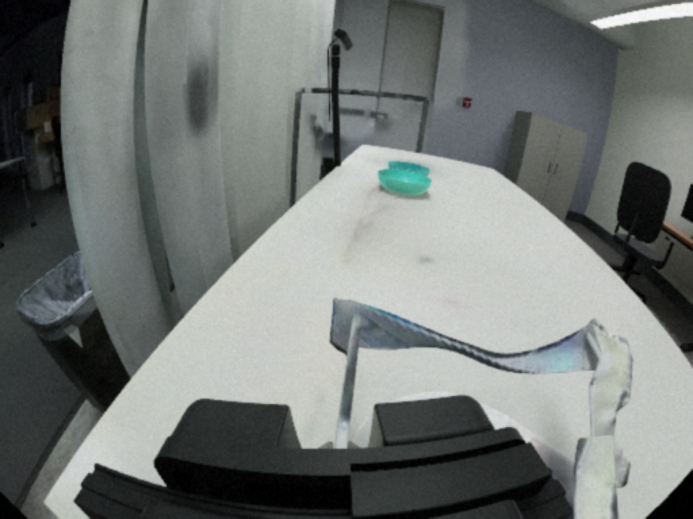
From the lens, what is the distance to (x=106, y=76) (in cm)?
33.0

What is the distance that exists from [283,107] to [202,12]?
99.1 cm

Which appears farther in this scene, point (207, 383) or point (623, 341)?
point (207, 383)

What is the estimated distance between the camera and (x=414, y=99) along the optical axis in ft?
4.985

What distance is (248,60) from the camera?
0.996m

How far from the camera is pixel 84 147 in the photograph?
351 mm

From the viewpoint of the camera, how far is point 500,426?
116 millimetres

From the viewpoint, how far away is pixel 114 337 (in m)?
0.504

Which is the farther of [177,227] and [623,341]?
[177,227]

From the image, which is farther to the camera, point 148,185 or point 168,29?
point 148,185

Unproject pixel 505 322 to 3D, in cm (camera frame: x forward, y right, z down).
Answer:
(33.3, 19.8, 7.8)

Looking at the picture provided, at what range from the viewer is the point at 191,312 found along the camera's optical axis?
0.295 metres

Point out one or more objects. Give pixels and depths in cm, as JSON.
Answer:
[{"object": "green bowl", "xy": [420, 185], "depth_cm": 72.9}]

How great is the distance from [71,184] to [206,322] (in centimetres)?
39.6

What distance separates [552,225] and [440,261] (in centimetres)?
54.3

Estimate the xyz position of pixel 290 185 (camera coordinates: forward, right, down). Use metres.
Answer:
(1.889, -0.365, -0.479)

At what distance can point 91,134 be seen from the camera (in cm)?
35.2

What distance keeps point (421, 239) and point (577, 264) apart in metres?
0.365
